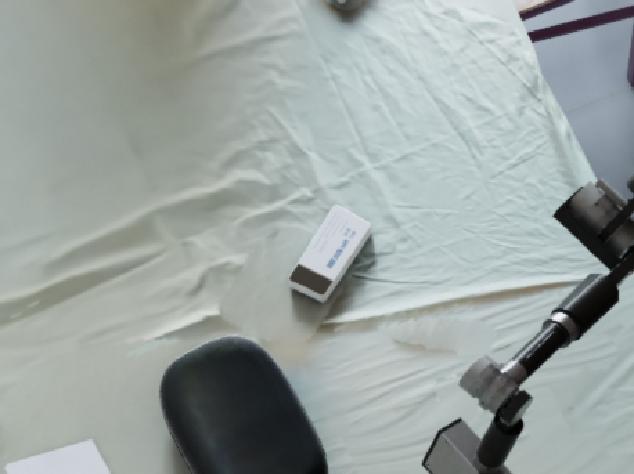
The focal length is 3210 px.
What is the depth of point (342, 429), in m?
4.685
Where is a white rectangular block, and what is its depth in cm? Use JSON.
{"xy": [330, 241], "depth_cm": 475.2}
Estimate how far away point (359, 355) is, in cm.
472.2
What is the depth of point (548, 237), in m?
4.784
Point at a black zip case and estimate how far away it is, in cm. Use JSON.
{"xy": [241, 465], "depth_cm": 455.8}
